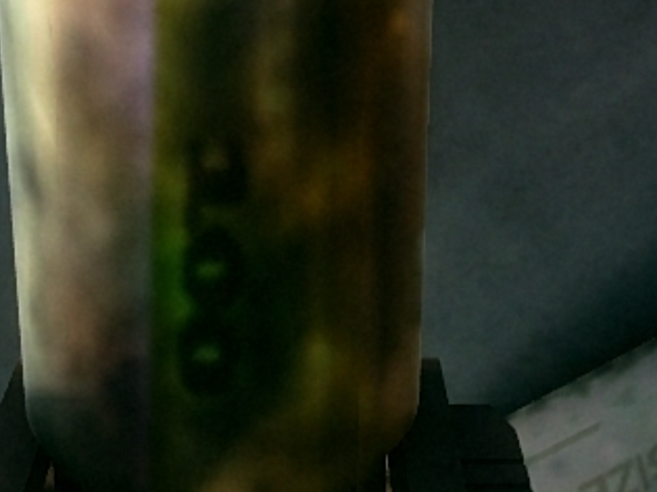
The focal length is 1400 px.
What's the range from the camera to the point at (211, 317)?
From where the picture was taken, the point at (211, 317) is about 0.114m away.
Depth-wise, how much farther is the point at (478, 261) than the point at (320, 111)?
Relative to the point at (320, 111), the point at (478, 261) is further back by 0.167m.
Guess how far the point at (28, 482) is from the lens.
The distance between the lens and the point at (28, 482) is 0.121m.
